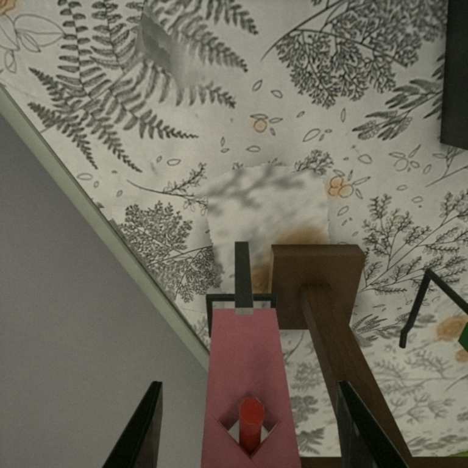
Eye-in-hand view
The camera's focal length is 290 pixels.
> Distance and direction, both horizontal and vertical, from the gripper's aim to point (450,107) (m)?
0.118m to the right; 0.114m up
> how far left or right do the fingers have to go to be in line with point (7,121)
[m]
0.164m to the left
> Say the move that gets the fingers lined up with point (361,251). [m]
0.085m to the right; 0.024m up
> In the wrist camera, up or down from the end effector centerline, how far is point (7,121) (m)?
0.114m up
